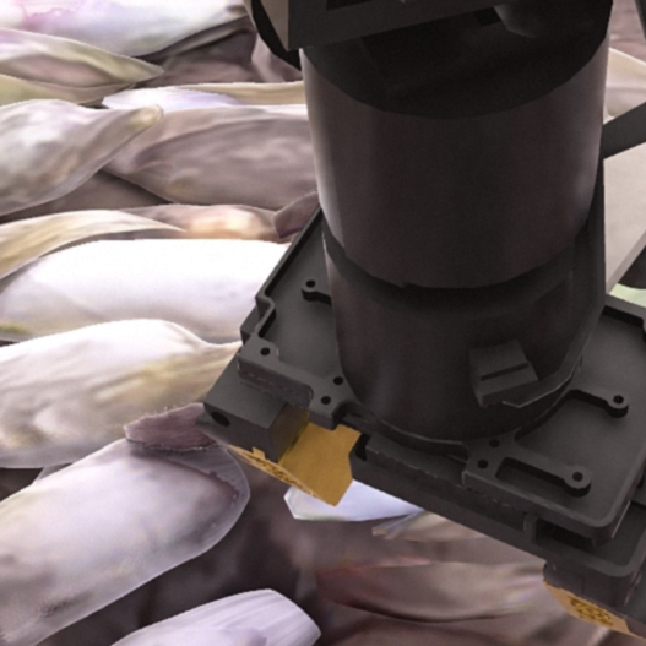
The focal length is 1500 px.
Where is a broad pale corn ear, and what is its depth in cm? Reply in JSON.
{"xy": [183, 508], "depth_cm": 58.8}
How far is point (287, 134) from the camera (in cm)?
78.2
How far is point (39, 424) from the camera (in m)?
0.651
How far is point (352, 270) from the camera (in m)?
0.313
